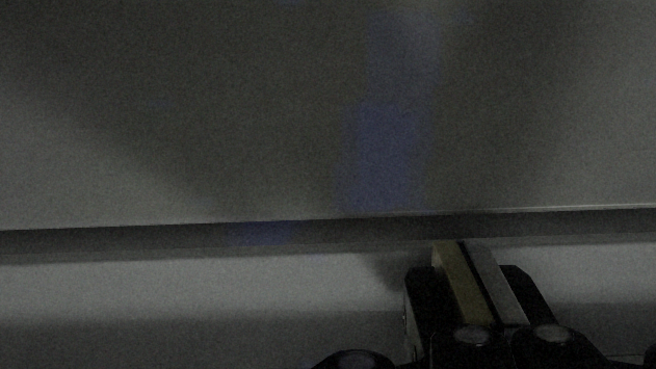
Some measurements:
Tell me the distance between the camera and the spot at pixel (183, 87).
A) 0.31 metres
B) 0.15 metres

B) 0.15 metres

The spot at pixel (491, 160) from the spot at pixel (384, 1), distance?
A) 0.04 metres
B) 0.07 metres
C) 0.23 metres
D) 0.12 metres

A) 0.04 metres

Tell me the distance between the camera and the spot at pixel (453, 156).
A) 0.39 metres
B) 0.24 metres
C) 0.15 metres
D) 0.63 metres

C) 0.15 metres

